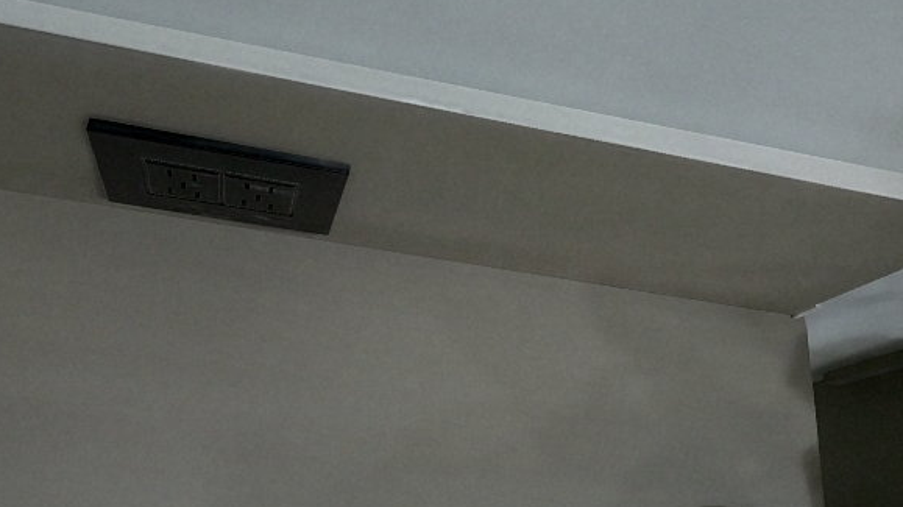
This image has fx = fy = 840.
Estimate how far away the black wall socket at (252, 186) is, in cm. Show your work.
Actual size ≈ 12.1 cm
Opposite edges: (95, 158), (339, 202)
Apparent size = √((339 - 95)² + (202 - 158)²) = 248 px
Depth = focal length × actual size / apparent size = 840 × 12.1 / 248 = 41.0 cm
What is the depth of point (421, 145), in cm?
38.9
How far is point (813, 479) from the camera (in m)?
0.535
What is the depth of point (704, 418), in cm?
53.2
